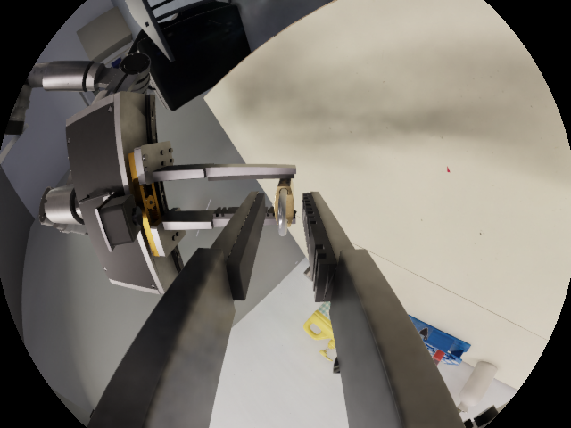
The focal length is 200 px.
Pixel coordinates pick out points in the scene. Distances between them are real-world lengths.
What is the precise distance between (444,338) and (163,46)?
127.4 centimetres

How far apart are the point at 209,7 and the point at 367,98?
4.692ft

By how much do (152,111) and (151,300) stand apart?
4.076 ft

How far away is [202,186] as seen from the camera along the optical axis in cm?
132.9

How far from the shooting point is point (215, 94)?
1.276ft

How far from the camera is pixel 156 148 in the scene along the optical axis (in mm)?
114

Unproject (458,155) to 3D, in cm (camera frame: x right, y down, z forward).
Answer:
(15.1, -5.1, 12.5)

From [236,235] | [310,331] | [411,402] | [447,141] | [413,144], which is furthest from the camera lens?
[310,331]

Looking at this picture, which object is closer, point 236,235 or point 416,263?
point 236,235

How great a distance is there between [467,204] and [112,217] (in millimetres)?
284

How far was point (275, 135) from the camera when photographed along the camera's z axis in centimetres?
34.5

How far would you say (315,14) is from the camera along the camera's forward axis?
120 mm

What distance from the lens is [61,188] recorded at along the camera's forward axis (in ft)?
0.38

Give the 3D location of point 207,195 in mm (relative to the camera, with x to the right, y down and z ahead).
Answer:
(-523, -123, 1278)

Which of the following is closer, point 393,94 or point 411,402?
point 411,402

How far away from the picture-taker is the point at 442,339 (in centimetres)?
31.9

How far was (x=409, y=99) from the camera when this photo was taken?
0.13 meters
